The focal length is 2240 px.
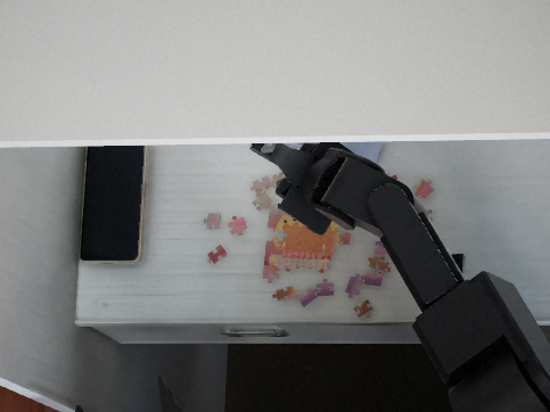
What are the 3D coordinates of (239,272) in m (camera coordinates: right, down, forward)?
(-0.042, 0.080, 2.675)

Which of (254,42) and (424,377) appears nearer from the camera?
(254,42)

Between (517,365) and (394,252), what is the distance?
19.9 cm

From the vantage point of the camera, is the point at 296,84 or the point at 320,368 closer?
the point at 296,84

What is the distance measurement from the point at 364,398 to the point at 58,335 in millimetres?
782

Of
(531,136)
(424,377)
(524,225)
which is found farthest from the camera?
(424,377)

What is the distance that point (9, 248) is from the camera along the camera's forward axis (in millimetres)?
2498

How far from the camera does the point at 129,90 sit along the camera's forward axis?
6.076ft

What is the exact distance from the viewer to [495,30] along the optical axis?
179.1 cm

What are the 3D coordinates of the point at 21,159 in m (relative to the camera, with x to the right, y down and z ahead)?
(-0.288, -0.052, 2.536)

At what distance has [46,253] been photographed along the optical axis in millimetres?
2612

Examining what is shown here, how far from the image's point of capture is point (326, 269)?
2.65 metres

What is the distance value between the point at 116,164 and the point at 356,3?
0.95 m

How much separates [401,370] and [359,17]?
154.9 cm

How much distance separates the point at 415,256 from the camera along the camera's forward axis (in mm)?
2413

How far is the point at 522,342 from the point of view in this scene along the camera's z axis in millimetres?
2328

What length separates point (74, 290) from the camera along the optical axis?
2.71 m

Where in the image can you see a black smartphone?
(104, 174)
